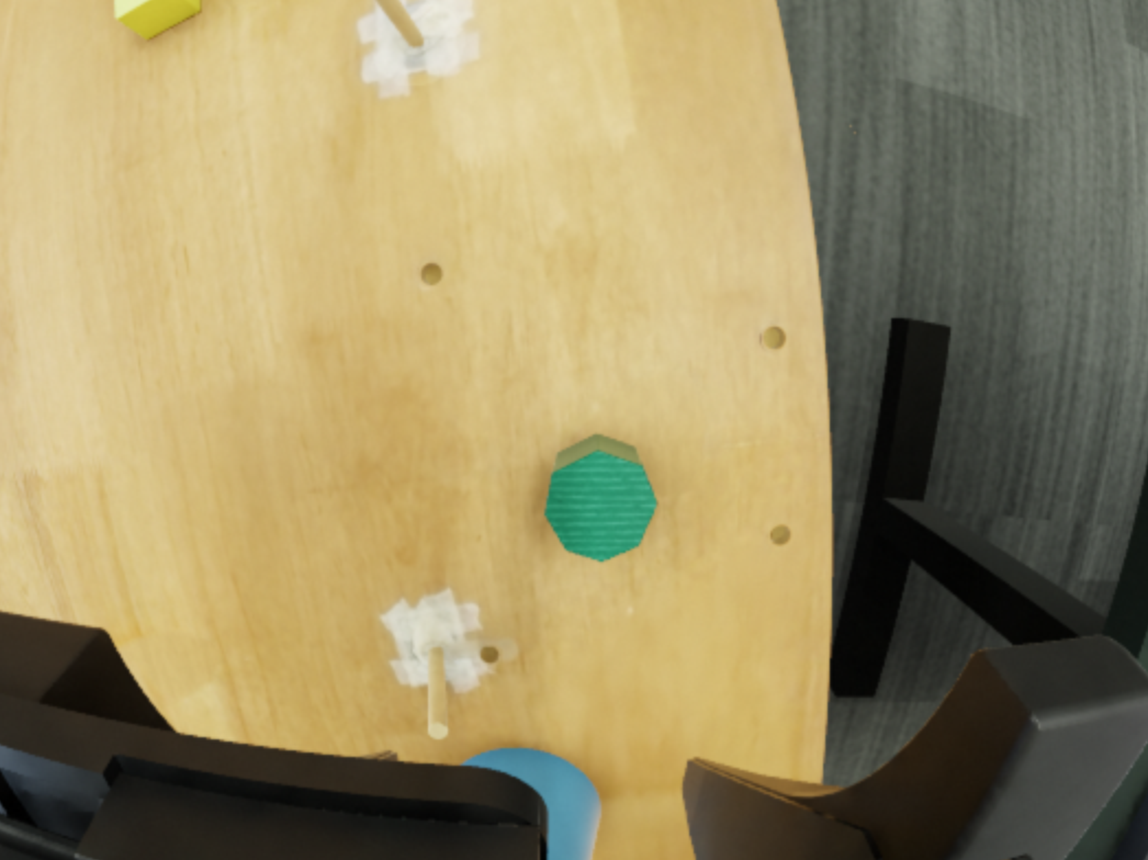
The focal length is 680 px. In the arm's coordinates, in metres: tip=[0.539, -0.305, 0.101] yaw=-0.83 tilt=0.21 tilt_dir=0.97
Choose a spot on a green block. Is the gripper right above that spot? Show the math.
Green block: at (595, 474)
Where the gripper would land: (562, 576)
Error right in the picture: about 0.010 m
Error up in the picture: about 0.051 m
Picture right, in the arm's axes = (cos(yaw), sin(yaw)) = (cos(-0.83), sin(-0.83)) = (0.675, -0.738)
Picture up, in the arm's axes = (-sin(yaw), cos(yaw)) = (0.738, 0.675)
Move = error right * picture right + error up * picture up = 0.010 * (0.675, -0.738) + 0.051 * (0.738, 0.675) = (0.044, 0.027) m
Target = tip + move = (0.539, -0.305) + (0.044, 0.027) = (0.583, -0.278) m
Length of the move = sqrt(0.044^2 + 0.027^2) = 0.052 m
Lined up (within 0.02 m)? 0.052 >= 0.02, so no
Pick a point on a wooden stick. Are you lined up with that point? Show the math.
Wooden stick: at (429, 643)
Where the gripper would land: (562, 576)
Error right in the picture: about -0.056 m
Error up in the picture: about -0.032 m
Picture right, in the arm's axes = (cos(yaw), sin(yaw)) = (cos(-0.83), sin(-0.83)) = (0.675, -0.738)
Picture up, in the arm's axes = (-sin(yaw), cos(yaw)) = (0.738, 0.675)
Move = error right * picture right + error up * picture up = -0.056 * (0.675, -0.738) + (-0.032) * (0.738, 0.675) = (-0.061, 0.020) m
Target = tip + move = (0.539, -0.305) + (-0.061, 0.020) = (0.478, -0.285) m
Length of the move = sqrt((-0.061)^2 + 0.020^2) = 0.064 m
Lined up (within 0.02 m)? 0.064 >= 0.02, so no
